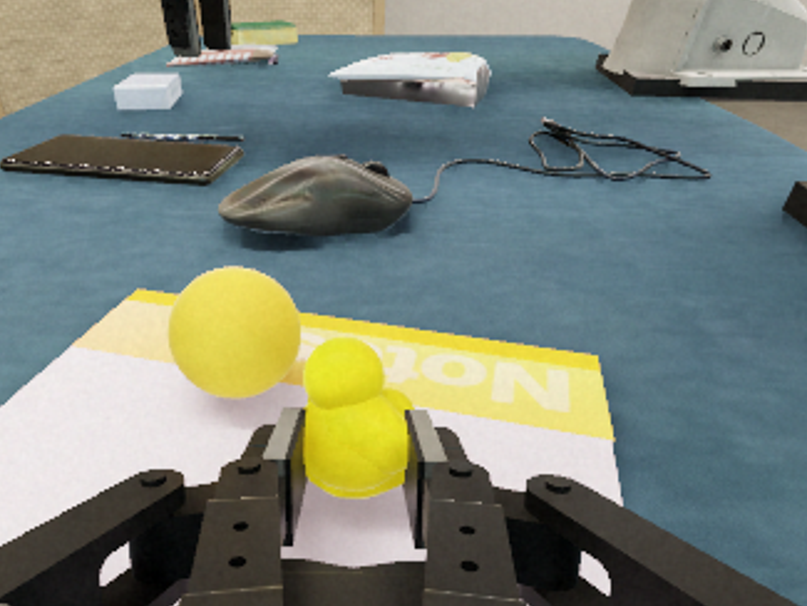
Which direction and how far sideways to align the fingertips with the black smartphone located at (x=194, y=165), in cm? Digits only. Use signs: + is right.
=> -11.8
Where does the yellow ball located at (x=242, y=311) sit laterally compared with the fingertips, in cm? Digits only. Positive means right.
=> -3.5
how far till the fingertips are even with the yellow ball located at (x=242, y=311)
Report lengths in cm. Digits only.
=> 2.6
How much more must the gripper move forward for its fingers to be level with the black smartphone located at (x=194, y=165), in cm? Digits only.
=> 27.5
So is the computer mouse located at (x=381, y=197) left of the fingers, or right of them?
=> right
